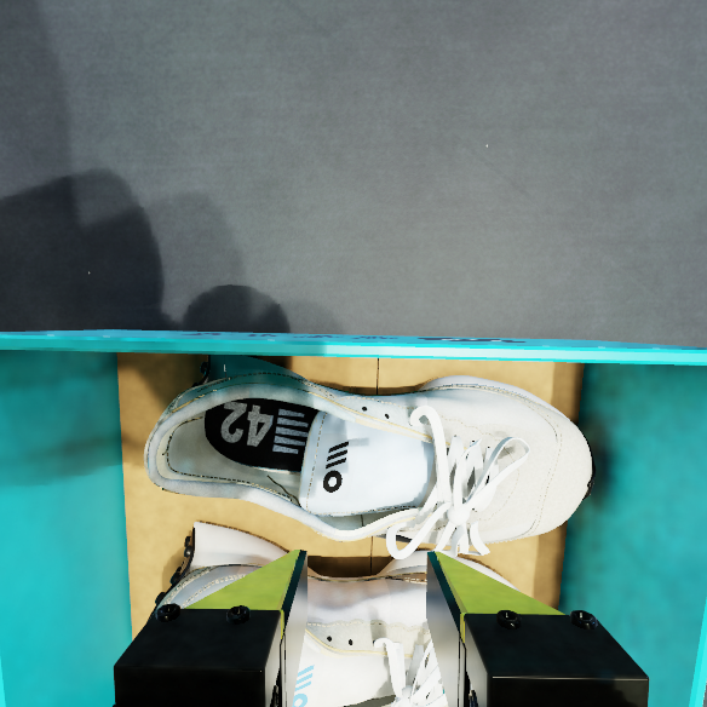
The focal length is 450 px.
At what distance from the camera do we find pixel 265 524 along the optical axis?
346 millimetres

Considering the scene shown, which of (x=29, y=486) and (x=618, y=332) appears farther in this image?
(x=618, y=332)

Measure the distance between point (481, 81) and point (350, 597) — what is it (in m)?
0.37

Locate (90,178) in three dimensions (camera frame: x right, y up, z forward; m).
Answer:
(-0.195, 0.127, 0.336)

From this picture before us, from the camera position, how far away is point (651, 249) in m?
0.35

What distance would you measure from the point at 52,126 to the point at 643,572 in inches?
19.51

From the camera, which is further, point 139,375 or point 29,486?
point 139,375

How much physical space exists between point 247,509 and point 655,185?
390 millimetres

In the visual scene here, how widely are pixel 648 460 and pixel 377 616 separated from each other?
19.2 cm

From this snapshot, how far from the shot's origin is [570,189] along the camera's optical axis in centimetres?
34.4

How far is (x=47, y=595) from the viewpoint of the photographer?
251 mm

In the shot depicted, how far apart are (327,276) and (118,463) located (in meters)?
0.22

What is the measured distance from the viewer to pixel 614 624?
0.29 metres

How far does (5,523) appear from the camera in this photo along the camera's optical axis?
220mm

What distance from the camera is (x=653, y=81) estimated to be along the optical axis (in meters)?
0.34

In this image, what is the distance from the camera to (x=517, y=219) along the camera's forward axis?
1.130 feet

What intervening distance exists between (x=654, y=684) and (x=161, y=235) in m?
0.43

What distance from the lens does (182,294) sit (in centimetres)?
34.3

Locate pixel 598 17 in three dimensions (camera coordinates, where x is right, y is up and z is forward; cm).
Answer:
(16.8, 22.9, 33.7)

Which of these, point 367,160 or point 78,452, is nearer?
point 78,452

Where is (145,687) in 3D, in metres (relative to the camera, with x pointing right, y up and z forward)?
(-0.028, -0.046, 0.056)
